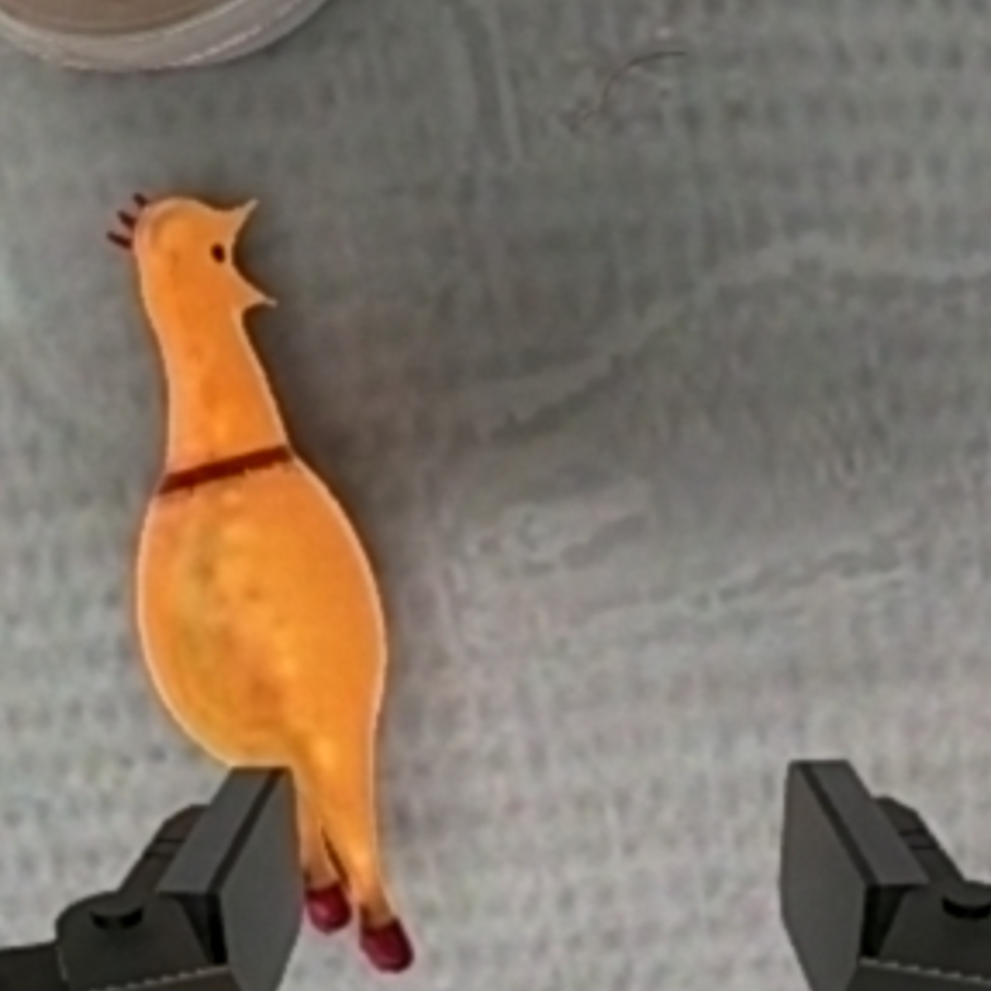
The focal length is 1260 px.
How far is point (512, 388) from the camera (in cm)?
23.9
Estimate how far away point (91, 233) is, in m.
0.228
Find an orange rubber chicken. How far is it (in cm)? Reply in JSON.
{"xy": [246, 574], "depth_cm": 20.7}
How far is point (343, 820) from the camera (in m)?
0.221
